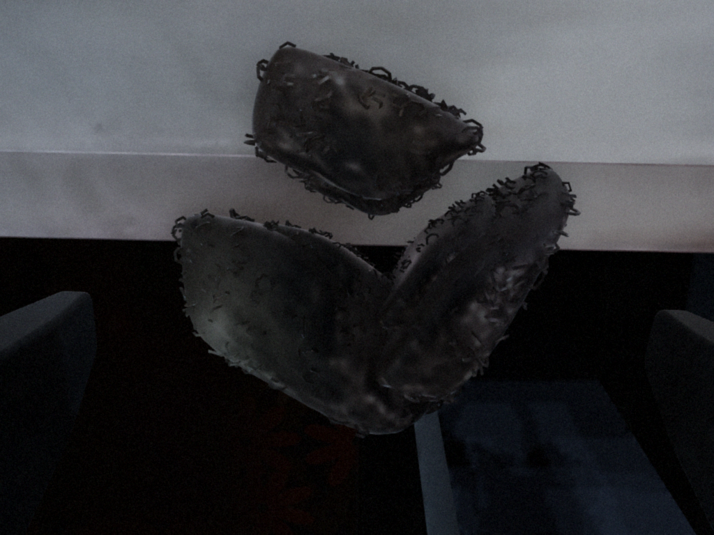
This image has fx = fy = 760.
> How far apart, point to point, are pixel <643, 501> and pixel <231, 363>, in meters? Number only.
0.392
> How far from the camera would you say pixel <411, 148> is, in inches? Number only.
5.8
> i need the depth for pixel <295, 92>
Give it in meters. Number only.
0.147
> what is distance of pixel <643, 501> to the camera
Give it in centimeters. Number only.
47.8
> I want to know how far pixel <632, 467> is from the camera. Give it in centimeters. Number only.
51.4
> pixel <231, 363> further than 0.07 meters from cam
yep
